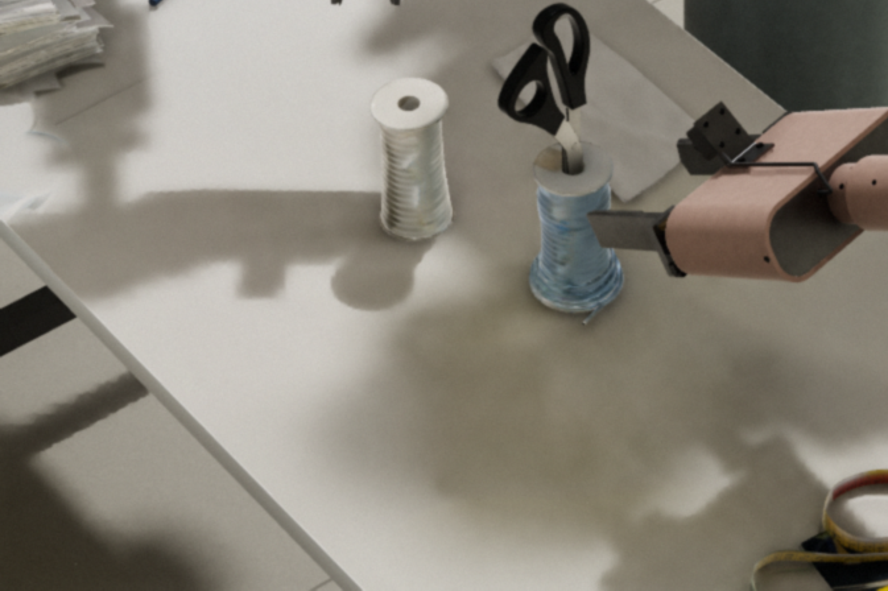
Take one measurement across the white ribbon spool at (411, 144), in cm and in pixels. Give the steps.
Actual span: about 11.7 cm
Opposite edges: (407, 77), (417, 241)
Apparent span = sqrt((417 - 407)^2 + (241 - 77)^2) = 164 px
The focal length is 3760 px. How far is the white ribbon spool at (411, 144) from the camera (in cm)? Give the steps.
Distance = focal length * actual span / apparent span = 3760 * 11.7 / 164 = 268.2 cm
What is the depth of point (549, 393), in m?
2.499
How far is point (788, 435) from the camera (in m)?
2.463
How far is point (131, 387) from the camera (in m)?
3.558
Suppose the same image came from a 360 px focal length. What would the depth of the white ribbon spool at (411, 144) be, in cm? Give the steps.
Distance = focal length * actual span / apparent span = 360 * 11.7 / 164 = 25.7 cm
